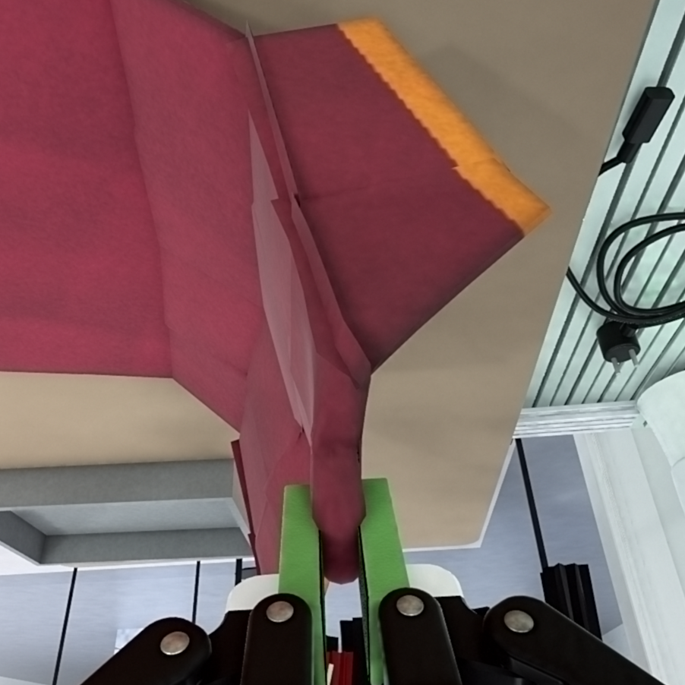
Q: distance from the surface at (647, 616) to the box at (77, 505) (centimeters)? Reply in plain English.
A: The surface at (647, 616) and the box at (77, 505) are 160.5 centimeters apart.
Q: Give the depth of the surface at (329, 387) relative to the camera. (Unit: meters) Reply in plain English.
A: Relative to the camera, the surface at (329, 387) sits at a depth of 0.141 meters.
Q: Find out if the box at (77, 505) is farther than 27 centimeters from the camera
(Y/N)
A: Y
